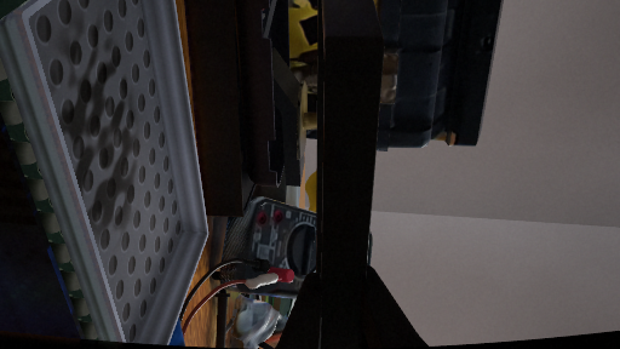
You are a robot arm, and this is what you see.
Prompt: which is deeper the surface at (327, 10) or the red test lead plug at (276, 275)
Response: red test lead plug at (276, 275)

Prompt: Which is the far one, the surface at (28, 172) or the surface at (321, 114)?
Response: surface at (321, 114)

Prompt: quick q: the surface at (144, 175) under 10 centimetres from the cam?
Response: No.

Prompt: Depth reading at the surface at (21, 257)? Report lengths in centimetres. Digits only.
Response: 13.1

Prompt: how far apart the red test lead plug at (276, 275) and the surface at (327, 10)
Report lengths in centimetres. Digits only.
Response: 36.2

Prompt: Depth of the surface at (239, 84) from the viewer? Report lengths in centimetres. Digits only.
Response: 39.1

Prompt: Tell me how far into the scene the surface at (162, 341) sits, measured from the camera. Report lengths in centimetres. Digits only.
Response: 19.8

